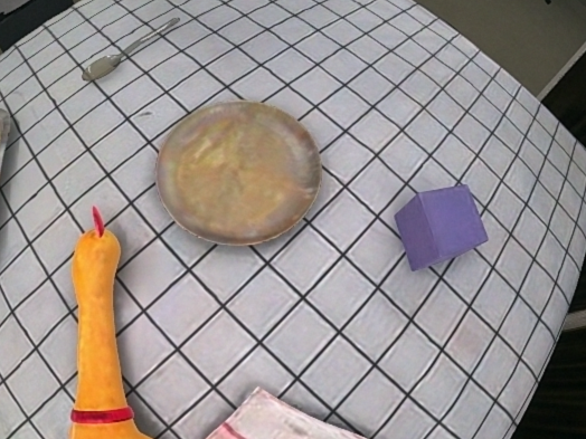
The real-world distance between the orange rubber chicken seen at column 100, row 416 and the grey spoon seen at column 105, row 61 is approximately 33.2 centimetres.
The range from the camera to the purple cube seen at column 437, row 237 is 23.7 centimetres.
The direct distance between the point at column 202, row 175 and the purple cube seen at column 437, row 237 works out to 18.8 centimetres.
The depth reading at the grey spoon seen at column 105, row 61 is 31.3 centimetres.
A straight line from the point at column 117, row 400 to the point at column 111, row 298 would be 7.1 centimetres long.
